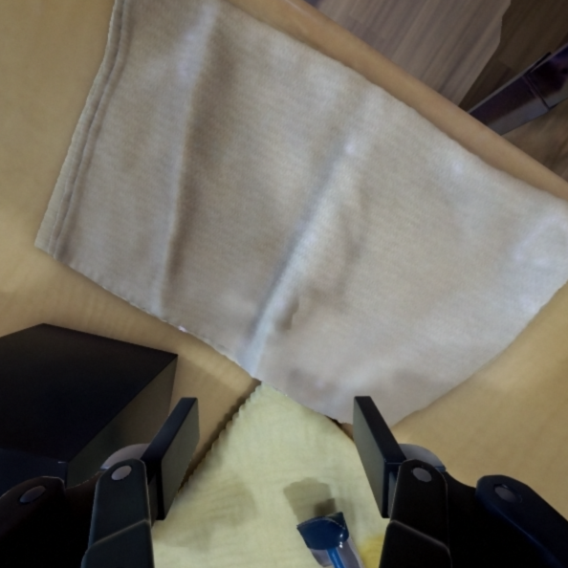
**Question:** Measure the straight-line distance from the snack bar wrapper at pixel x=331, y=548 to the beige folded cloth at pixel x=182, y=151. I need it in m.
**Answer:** ~0.315 m

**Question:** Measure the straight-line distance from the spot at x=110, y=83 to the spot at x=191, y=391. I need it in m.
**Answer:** ~0.240 m

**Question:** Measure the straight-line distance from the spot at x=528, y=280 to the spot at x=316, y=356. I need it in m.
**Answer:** ~0.158 m

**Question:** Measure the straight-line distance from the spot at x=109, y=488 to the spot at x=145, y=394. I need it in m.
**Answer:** ~0.120 m

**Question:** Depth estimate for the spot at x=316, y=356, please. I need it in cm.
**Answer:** I'd estimate 20.1 cm.

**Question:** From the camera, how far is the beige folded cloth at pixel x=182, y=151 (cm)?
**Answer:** Roughly 17.6 cm.

